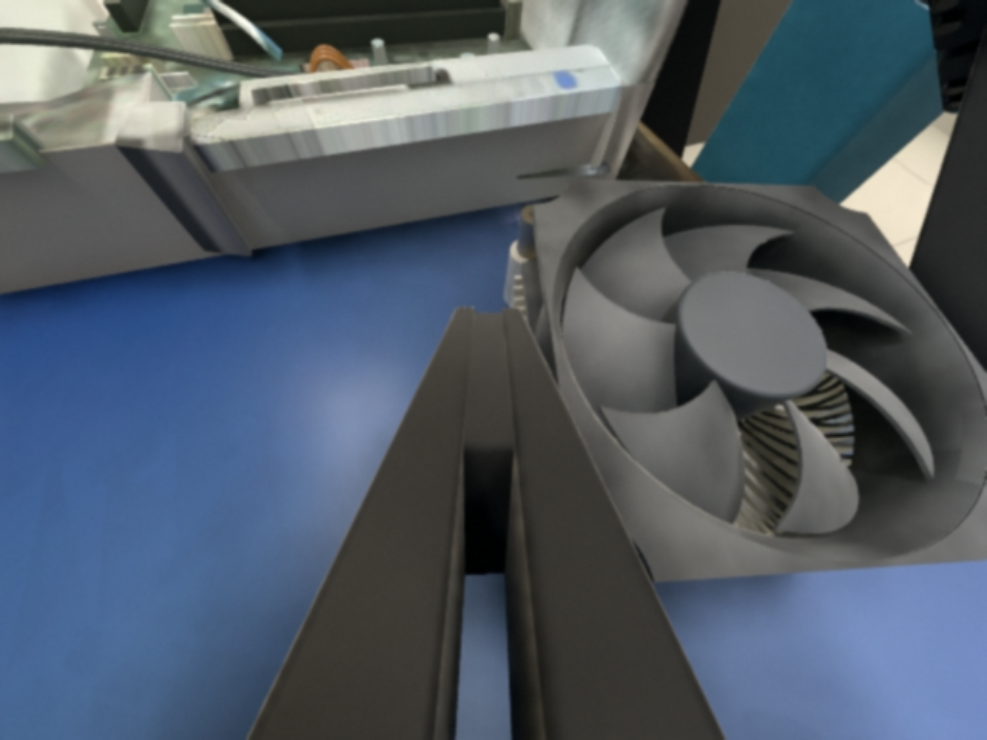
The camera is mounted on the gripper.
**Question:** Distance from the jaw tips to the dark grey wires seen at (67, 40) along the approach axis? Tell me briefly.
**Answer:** That'd be 7.4 cm.

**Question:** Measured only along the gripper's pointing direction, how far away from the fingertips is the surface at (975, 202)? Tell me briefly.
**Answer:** 0.7 cm in the pointing direction.

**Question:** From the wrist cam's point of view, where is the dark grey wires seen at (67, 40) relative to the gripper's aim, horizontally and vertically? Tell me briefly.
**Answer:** The move is 12.8 cm left and 7.3 cm up.

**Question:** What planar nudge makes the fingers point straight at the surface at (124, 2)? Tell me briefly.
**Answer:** Just 16.7 cm left and 10.9 cm up.

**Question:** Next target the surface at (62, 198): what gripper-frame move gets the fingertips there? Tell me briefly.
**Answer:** I'd say 11.9 cm left, 3.1 cm up and 4.1 cm forward.

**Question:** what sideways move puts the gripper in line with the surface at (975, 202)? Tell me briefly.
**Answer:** For the surface at (975, 202): 9.7 cm right.

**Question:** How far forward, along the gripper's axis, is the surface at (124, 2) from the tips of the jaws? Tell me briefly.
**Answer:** About 15.4 cm, forward only.

